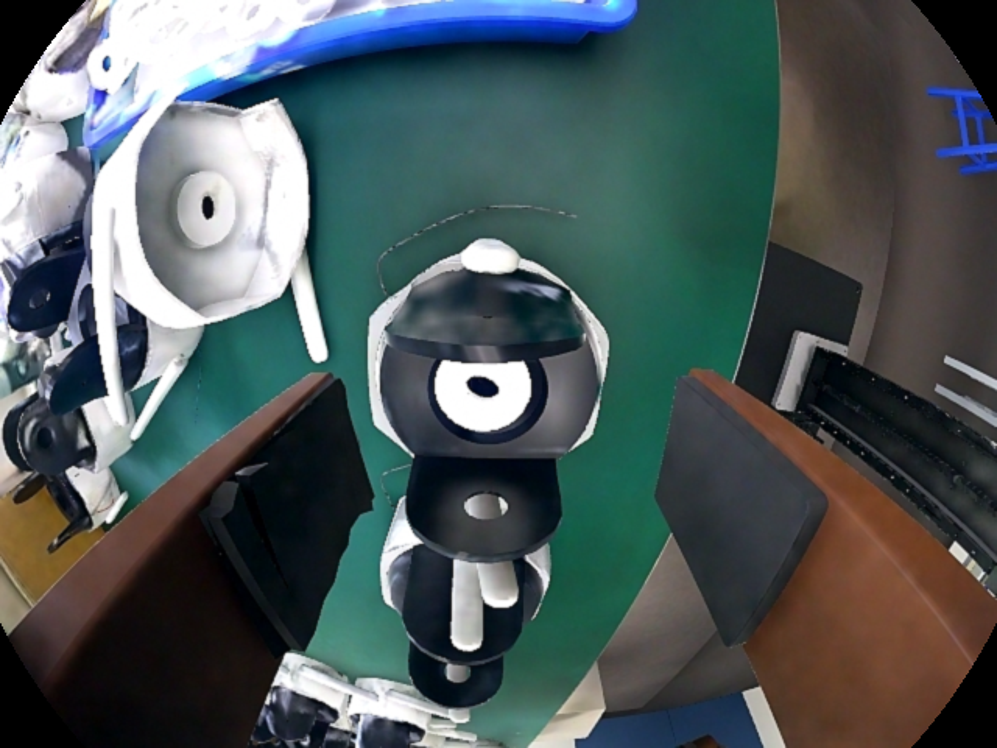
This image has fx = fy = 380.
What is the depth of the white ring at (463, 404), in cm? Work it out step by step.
Real span: about 4.2 cm
Edges: (436, 395), (529, 397)
Apparent span = sqrt((529 - 436)^2 + (397 - 395)^2) = 93 px
Depth = focal length * real span / apparent span = 380 * 4.2 / 93 = 17.2 cm
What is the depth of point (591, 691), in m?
1.14
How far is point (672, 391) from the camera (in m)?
0.25
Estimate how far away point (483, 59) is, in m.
0.18
